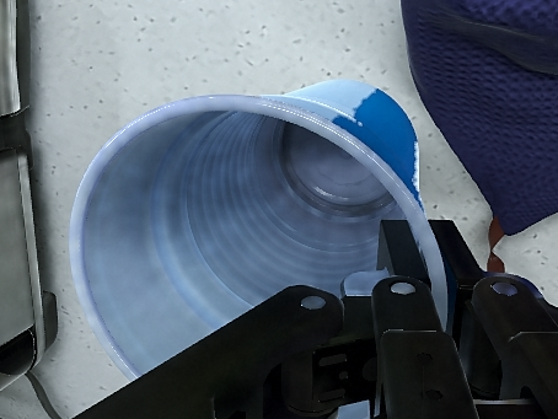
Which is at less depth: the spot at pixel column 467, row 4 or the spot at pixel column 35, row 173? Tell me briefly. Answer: The spot at pixel column 467, row 4.
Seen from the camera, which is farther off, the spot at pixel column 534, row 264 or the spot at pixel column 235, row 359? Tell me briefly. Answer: The spot at pixel column 534, row 264 is further away.
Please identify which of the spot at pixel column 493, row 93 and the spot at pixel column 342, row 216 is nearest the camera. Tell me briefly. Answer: Looks like the spot at pixel column 342, row 216.
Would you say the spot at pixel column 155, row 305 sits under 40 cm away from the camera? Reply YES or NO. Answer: YES.
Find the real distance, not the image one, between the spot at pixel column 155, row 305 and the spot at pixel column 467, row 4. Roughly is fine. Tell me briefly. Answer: That's roughly 16 cm.
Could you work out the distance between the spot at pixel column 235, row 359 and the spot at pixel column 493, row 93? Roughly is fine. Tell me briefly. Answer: Close to 25 cm.
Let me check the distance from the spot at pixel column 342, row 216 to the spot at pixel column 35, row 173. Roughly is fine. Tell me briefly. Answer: Roughly 30 cm.
